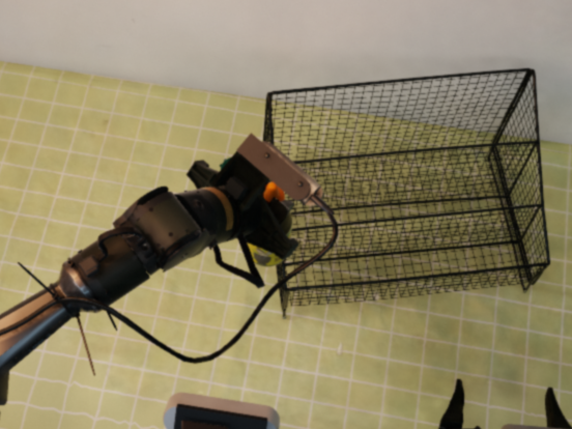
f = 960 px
Depth of the black wire rack at (530, 277) from the viewer?
a. 0.55 meters
b. 1.34 meters
c. 0.86 meters
d. 0.36 meters
-> b
Depth of the point at (270, 267) from the viewer?
a. 0.72 meters
b. 1.40 meters
-> b
Depth of the point at (392, 49) from the viewer?
a. 0.72 meters
b. 1.36 meters
-> b
Depth of the point at (161, 47) from the viewer?
a. 0.92 meters
b. 0.59 meters
c. 0.38 meters
d. 1.43 meters
-> d
Depth of the point at (303, 175) from the viewer?
a. 0.68 meters
b. 0.95 meters
-> b
